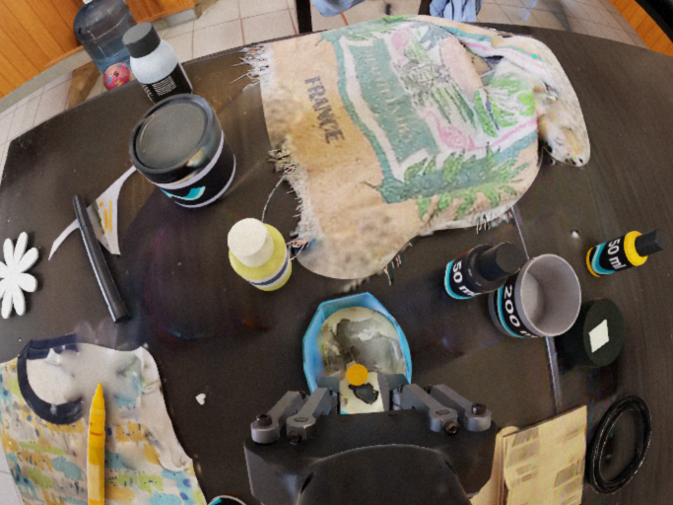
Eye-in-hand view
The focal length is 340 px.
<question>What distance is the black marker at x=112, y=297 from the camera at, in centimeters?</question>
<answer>24.2 centimeters.</answer>
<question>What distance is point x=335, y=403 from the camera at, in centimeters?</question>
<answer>15.1 centimeters.</answer>
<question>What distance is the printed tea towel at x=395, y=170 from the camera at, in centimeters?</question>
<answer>28.9 centimeters.</answer>
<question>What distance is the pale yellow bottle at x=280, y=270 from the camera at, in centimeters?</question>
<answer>21.1 centimeters.</answer>
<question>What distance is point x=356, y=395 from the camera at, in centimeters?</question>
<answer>24.3 centimeters.</answer>
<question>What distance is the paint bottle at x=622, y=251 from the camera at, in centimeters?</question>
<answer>22.6 centimeters.</answer>
